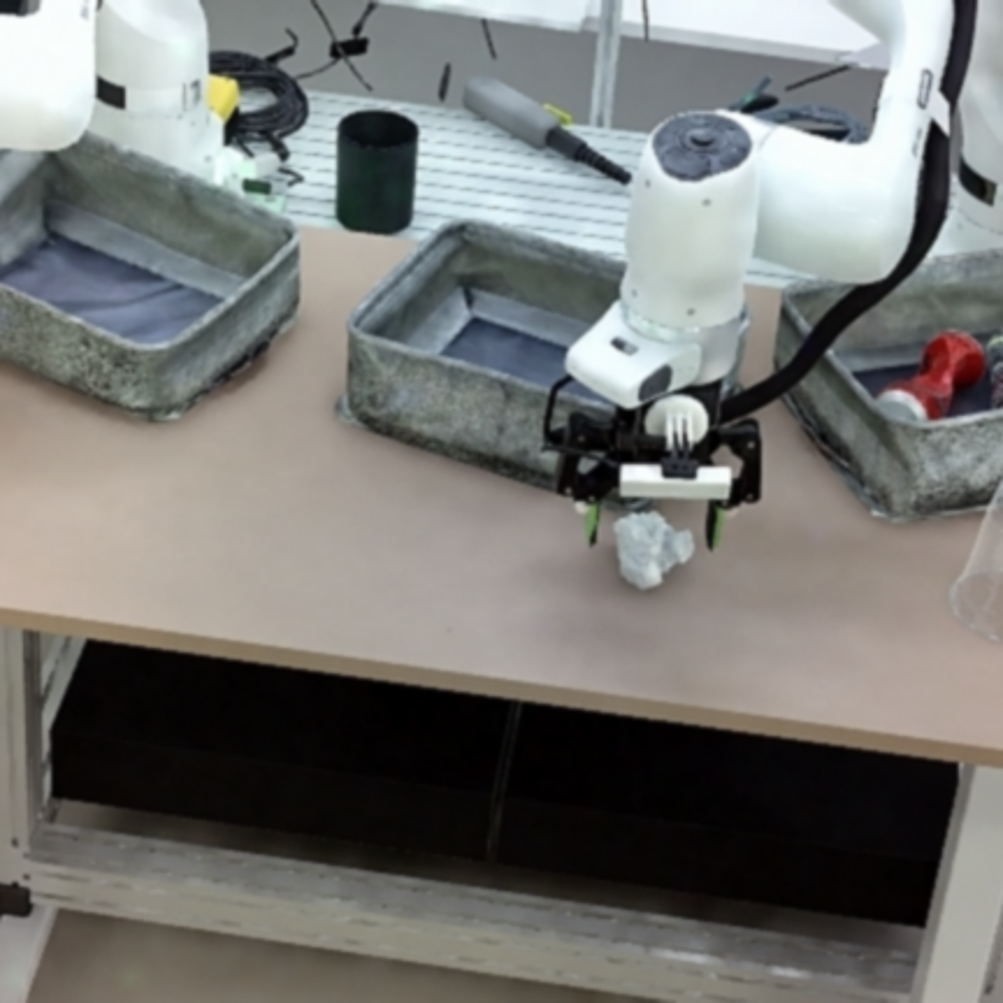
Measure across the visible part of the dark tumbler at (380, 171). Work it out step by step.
True size: about 7.7 cm
Opposite edges: (336, 170), (415, 173)
Size in pixels = sqrt((415 - 336)^2 + (173 - 170)^2) = 79 px
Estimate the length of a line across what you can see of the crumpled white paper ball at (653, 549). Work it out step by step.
True size: about 5.8 cm
Opposite edges: (617, 553), (694, 545)
Size in pixels = sqrt((694 - 617)^2 + (553 - 545)^2) = 77 px
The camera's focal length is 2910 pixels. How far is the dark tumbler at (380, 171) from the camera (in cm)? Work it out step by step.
Distance from the camera = focal length * true size / size in pixels = 2910 * 7.7 / 79 = 283.6 cm
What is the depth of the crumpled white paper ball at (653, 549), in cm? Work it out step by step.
Distance from the camera = focal length * true size / size in pixels = 2910 * 5.8 / 77 = 219.2 cm
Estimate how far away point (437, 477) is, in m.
2.31
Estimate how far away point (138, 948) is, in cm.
311.0
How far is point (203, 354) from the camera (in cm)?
234.3
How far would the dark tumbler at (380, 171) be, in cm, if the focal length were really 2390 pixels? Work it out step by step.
Distance from the camera = focal length * true size / size in pixels = 2390 * 7.7 / 79 = 232.9 cm
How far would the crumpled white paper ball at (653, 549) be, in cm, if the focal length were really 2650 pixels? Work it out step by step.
Distance from the camera = focal length * true size / size in pixels = 2650 * 5.8 / 77 = 199.6 cm
